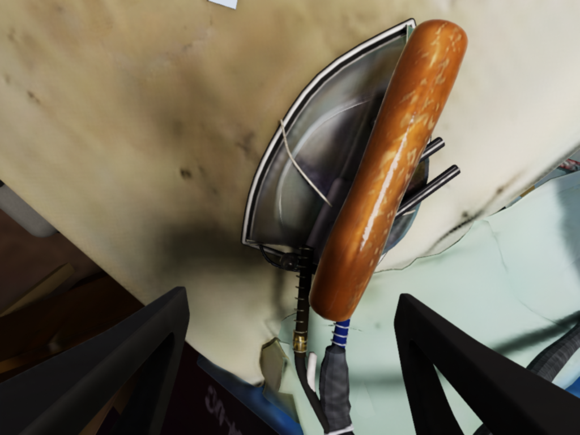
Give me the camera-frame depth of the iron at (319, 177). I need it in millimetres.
232
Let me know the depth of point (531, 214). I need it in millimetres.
298
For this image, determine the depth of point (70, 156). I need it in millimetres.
272
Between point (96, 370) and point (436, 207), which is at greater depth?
point (436, 207)
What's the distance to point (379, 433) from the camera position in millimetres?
349
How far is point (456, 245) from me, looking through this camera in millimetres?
305
